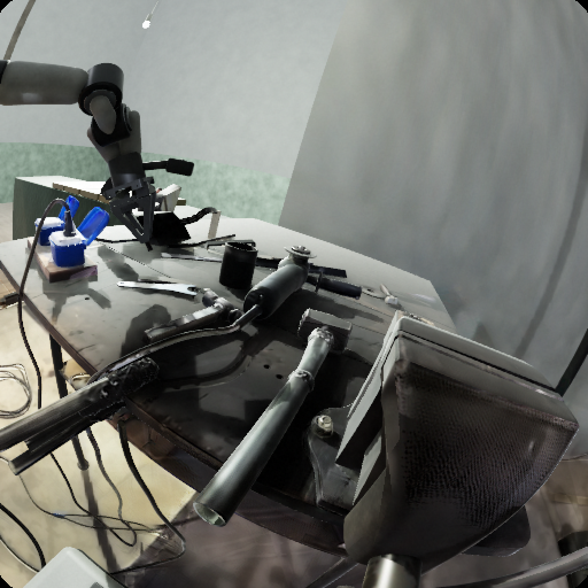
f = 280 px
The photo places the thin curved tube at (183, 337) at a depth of 285 millimeters.
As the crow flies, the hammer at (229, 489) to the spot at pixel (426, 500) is 121 millimeters.
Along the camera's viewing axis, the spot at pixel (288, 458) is 213 millimeters out.
